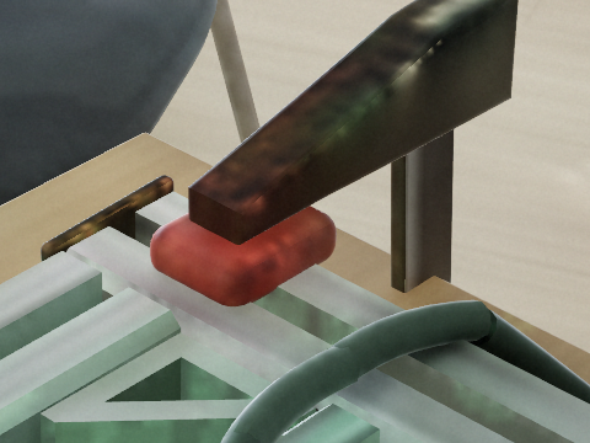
Input: What's the length of the vector from the surface at column 51, row 126 to the surface at column 334, row 89, in cm?
Output: 61.4 centimetres
Input: What's the length of the vector from the surface at column 395, row 442 to the surface at column 239, row 154, in cm?
Output: 7.8 centimetres
Input: What's the length of the vector from the surface at column 457, row 37 to the surface at column 202, row 249, in cm?
Output: 7.8 centimetres
Input: How far back from the lens is the surface at column 239, row 154, in cm?
Output: 51.0 centimetres
Input: Depth reading at the surface at column 395, row 442, in cm?
Output: 46.7 centimetres
Input: What depth does the camera see the surface at column 457, row 37 at, in cm?
Output: 53.4 centimetres
Input: What's the camera's distance to the surface at column 209, row 197, in cm?
Output: 50.1 centimetres
Input: Can you tell me which is farther away, the surface at column 51, row 126 or the surface at column 202, row 249?
Output: the surface at column 51, row 126
